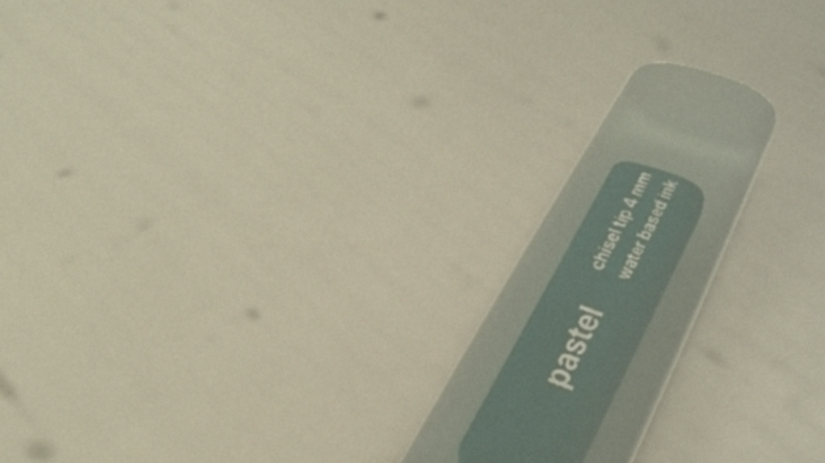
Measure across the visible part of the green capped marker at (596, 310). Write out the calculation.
Physical size ≈ 2.4 cm
Edge pixels: (514, 267), (680, 354)
Size in the image = √((680 - 514)² + (354 - 267)²) = 187 px
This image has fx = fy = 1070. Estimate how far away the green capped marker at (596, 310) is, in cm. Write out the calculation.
Distance from the camera = focal length × physical size / size in the image = 1070 × 2.4 / 187 = 13.7 cm
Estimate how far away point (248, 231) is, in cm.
16.6
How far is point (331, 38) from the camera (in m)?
0.190
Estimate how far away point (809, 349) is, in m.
0.148
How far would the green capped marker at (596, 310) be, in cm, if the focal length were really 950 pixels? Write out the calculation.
Distance from the camera = focal length × physical size / size in the image = 950 × 2.4 / 187 = 12.2 cm
